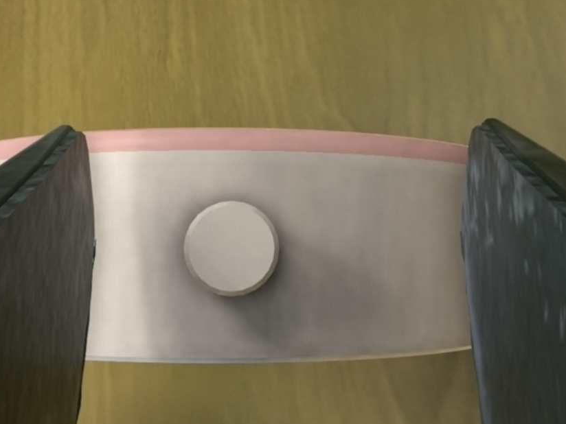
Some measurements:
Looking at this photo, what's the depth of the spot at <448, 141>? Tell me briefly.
Maybe 17.5 cm.
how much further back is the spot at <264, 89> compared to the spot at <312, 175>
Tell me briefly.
11.4 cm farther.
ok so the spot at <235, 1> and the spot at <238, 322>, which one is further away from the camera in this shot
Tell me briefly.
My answer is the spot at <235, 1>.
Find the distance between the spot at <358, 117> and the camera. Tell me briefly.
18.8 cm.
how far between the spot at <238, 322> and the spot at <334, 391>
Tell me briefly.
roughly 9.7 cm
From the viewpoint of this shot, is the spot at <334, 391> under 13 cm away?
No
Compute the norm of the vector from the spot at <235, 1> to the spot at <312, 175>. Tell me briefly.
~13.7 cm
